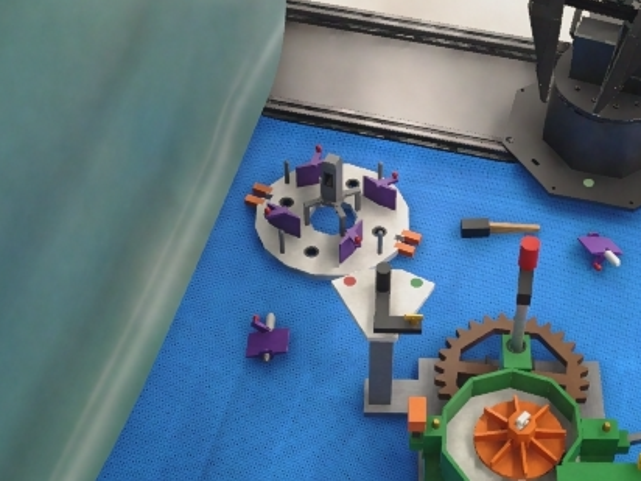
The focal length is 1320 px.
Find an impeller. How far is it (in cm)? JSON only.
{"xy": [514, 447], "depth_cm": 108.3}
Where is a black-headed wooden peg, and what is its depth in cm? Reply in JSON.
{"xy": [469, 229], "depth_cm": 130.0}
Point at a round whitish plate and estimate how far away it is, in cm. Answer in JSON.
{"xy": [383, 215], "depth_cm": 131.2}
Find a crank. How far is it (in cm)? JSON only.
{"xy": [528, 252], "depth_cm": 108.3}
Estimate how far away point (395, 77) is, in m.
1.47
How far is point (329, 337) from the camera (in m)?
1.21
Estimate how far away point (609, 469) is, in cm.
105.7
